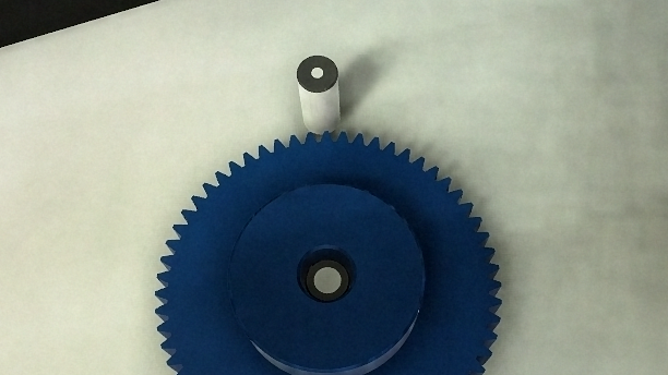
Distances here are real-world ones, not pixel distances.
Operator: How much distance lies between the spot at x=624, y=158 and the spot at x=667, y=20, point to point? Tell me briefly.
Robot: Roughly 0.035 m in a straight line.
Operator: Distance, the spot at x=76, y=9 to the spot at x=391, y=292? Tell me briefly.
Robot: The distance is about 0.103 m.
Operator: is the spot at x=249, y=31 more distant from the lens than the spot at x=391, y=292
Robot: yes
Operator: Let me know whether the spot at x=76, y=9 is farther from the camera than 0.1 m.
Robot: yes
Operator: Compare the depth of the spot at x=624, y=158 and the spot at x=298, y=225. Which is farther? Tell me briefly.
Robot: The spot at x=624, y=158 is farther.
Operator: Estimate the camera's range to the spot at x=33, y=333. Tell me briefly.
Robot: Estimated at 0.159 m.
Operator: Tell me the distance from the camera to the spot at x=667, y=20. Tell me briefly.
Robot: 0.179 m.
